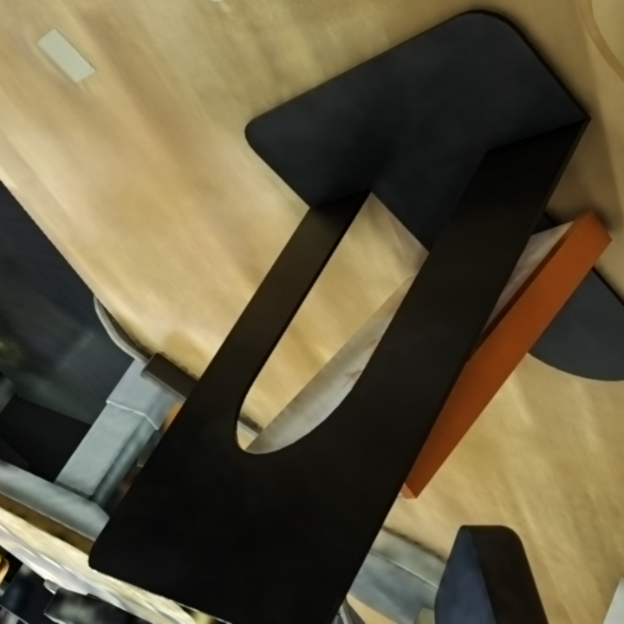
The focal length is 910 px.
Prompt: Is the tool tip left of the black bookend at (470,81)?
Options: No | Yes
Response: Yes

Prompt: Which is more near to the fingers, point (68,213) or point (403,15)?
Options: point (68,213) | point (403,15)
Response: point (403,15)

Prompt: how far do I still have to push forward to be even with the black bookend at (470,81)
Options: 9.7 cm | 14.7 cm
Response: 14.7 cm

